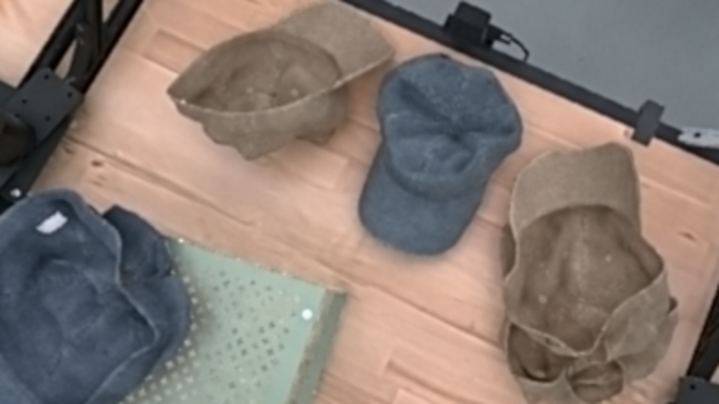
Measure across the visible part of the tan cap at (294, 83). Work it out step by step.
Actual size ≈ 17.3 cm
Endpoints: (239, 34), (339, 123)
Size in the image = √((339 - 239)² + (123 - 34)²) = 134 px
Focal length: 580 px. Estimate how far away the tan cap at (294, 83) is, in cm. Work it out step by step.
Distance from the camera = focal length · actual size / size in the image = 580 · 17.3 / 134 = 74.9 cm
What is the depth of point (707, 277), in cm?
73.0
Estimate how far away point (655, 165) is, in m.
0.758
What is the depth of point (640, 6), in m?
1.726
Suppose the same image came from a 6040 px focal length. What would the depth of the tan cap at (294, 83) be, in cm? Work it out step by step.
Distance from the camera = focal length · actual size / size in the image = 6040 · 17.3 / 134 = 779.8 cm
